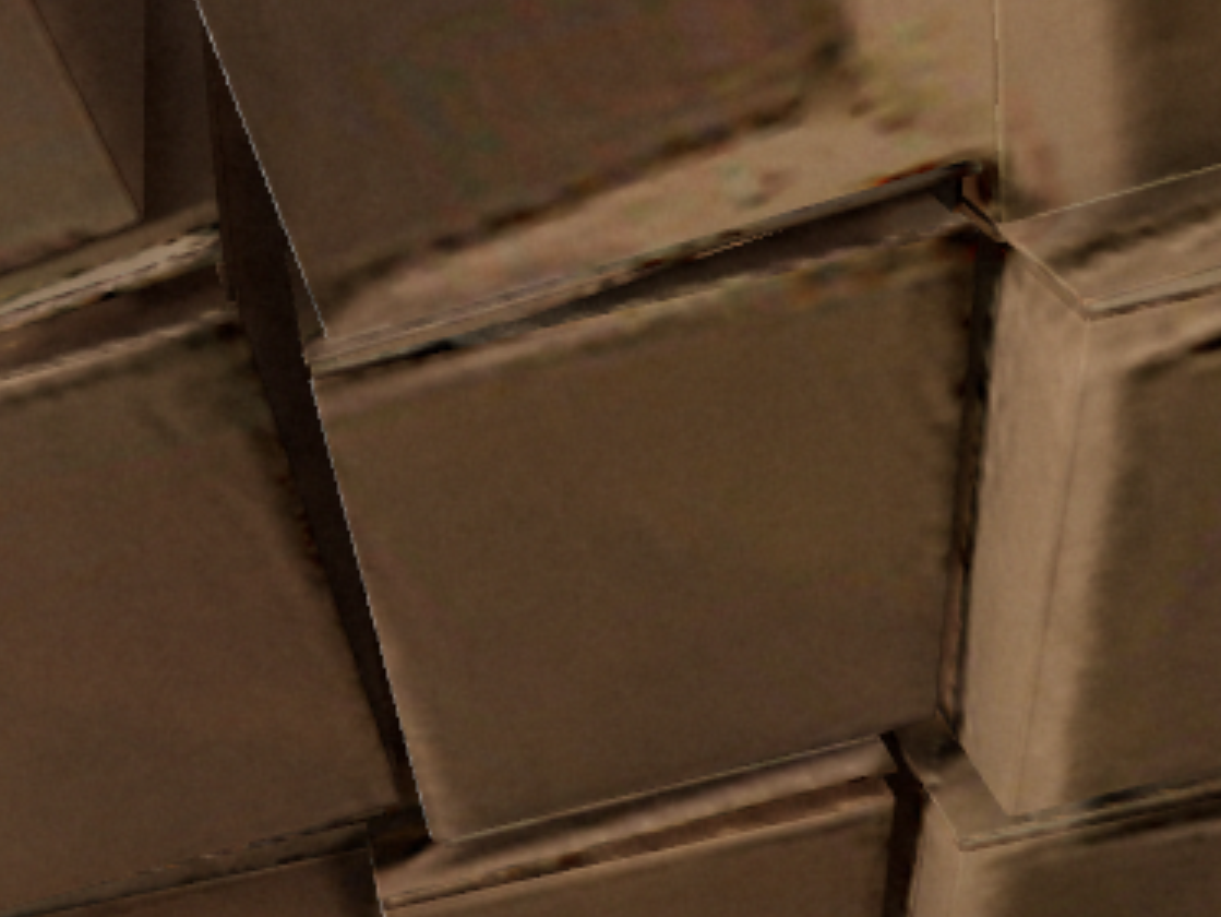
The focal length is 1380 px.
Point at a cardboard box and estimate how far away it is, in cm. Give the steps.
Location: (626, 558)
Endpoints: (350, 535), (958, 474)
Span in pixels = √((958 - 350)² + (535 - 474)²) = 611 px
Actual span ≈ 9.0 cm
Depth = focal length · actual span / span in pixels = 1380 · 9.0 / 611 = 20.3 cm
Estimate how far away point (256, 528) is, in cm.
19.0
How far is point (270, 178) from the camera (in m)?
0.16
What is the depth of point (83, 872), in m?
0.23
